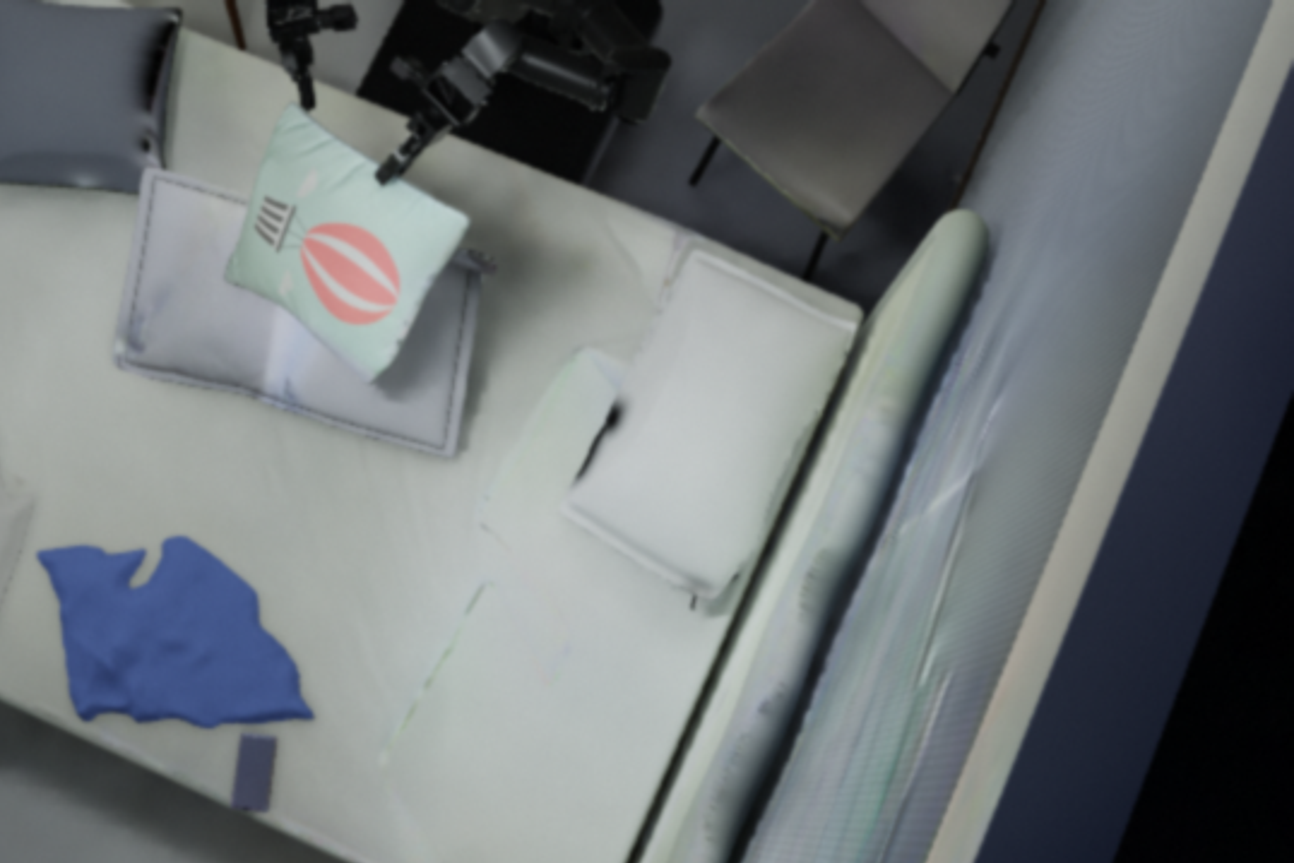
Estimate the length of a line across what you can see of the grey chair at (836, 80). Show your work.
Physical span ~ 40.0 cm
Endpoints: (779, 33), (915, 146)
Apparent span = sqrt((915 - 779)**2 + (146 - 33)**2) = 177 px
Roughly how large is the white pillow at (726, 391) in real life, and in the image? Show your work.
Physical span ~ 67.0 cm
Endpoints: (638, 564), (779, 287)
Apparent span = sqrt((779 - 638)**2 + (564 - 287)**2) = 311 px
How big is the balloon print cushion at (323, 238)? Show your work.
Physical span ~ 39.2 cm
Endpoints: (252, 191), (422, 303)
Apparent span = sqrt((422 - 252)**2 + (303 - 191)**2) = 204 px
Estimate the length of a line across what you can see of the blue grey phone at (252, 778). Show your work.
Physical span ~ 15.4 cm
Endpoints: (248, 809), (259, 733)
Apparent span = sqrt((259 - 248)**2 + (809 - 733)**2) = 77 px
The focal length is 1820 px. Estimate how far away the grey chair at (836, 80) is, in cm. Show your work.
Distance = focal length * physical span / apparent span = 1820 * 40.0 / 177 = 411.3 cm
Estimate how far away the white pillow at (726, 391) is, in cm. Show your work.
Distance = focal length * physical span / apparent span = 1820 * 67.0 / 311 = 392.1 cm
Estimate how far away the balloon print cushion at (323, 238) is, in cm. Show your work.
Distance = focal length * physical span / apparent span = 1820 * 39.2 / 204 = 349.7 cm
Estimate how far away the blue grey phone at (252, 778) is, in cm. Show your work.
Distance = focal length * physical span / apparent span = 1820 * 15.4 / 77 = 364.0 cm
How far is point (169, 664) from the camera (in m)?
3.726
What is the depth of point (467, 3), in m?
3.337
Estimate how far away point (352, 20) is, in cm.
357.7
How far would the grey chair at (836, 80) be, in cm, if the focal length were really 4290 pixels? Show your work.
Distance = focal length * physical span / apparent span = 4290 * 40.0 / 177 = 969.5 cm
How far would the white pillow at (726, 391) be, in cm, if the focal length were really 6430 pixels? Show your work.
Distance = focal length * physical span / apparent span = 6430 * 67.0 / 311 = 1385.2 cm
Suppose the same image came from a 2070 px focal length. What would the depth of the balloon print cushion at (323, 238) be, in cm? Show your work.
Distance = focal length * physical span / apparent span = 2070 * 39.2 / 204 = 397.8 cm
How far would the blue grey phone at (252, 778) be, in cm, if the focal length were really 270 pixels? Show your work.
Distance = focal length * physical span / apparent span = 270 * 15.4 / 77 = 54.0 cm
